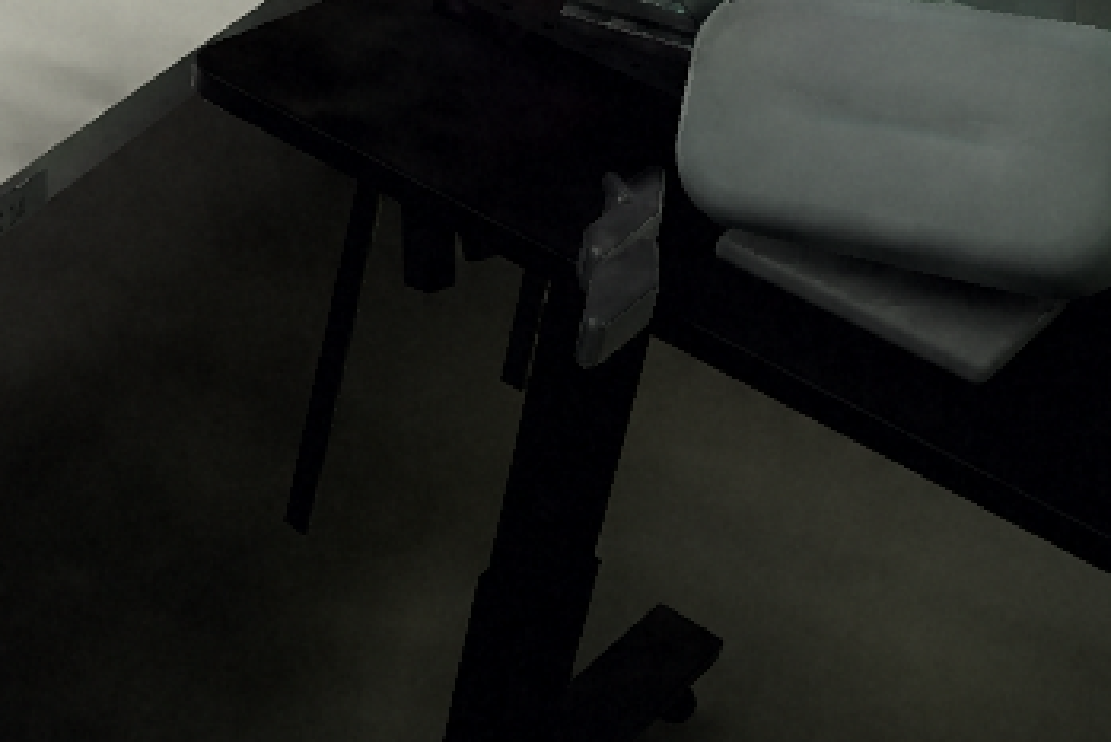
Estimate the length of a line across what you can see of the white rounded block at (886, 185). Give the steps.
Actual span: about 12.5 cm
Opposite edges: (854, 324), (929, 3)
Span in the image = sqrt((929 - 854)^2 + (324 - 3)^2) = 330 px
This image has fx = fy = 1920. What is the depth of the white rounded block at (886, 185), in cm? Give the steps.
Distance = focal length * actual span / span in the image = 1920 * 12.5 / 330 = 72.7 cm
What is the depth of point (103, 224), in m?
2.216
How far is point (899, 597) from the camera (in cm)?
186.1
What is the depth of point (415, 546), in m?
1.827
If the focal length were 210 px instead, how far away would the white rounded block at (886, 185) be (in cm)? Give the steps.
Distance = focal length * actual span / span in the image = 210 * 12.5 / 330 = 8.0 cm
